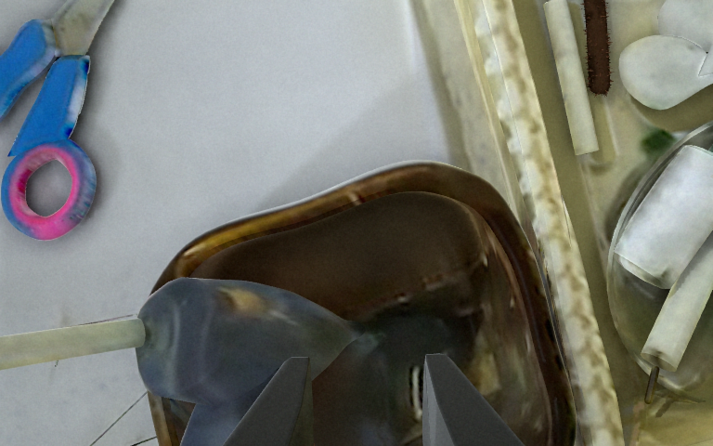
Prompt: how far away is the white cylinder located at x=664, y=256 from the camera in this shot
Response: 29.2 cm.

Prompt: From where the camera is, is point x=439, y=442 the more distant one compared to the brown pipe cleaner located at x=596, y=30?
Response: No.

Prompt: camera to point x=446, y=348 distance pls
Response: 32.0 cm.

